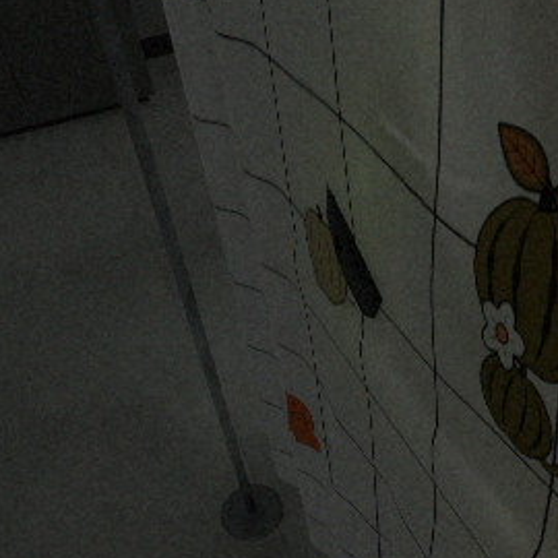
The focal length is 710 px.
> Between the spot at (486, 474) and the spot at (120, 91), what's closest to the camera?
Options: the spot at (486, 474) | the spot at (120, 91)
the spot at (486, 474)
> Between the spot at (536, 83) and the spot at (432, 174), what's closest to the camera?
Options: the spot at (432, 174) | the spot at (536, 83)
the spot at (536, 83)
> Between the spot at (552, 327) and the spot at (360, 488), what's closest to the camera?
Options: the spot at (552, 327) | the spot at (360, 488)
the spot at (552, 327)
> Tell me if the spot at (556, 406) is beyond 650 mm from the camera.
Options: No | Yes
No
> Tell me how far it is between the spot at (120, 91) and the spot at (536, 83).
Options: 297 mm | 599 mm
599 mm
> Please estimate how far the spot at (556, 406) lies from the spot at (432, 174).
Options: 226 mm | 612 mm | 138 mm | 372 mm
138 mm
